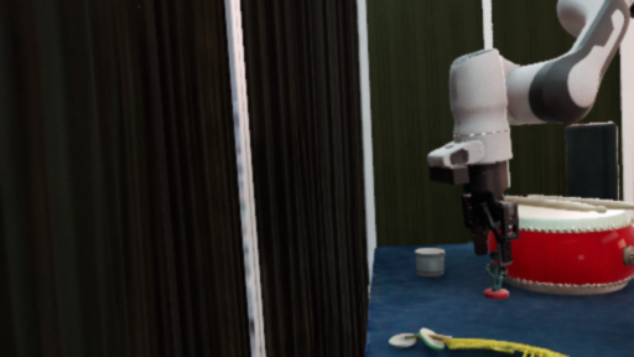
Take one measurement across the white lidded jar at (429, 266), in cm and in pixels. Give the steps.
Real size ≈ 5.2 cm
Edges: (416, 266), (442, 266)
Size in the image = 442 − 416 = 26 px
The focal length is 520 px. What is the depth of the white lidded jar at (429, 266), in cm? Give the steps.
Depth = focal length × real size / size in the image = 520 × 5.2 / 26 = 104.0 cm
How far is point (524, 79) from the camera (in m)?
0.806
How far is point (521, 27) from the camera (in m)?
2.460
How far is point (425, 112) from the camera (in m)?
2.538
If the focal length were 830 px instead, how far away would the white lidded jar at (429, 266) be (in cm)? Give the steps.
Depth = focal length × real size / size in the image = 830 × 5.2 / 26 = 166.0 cm
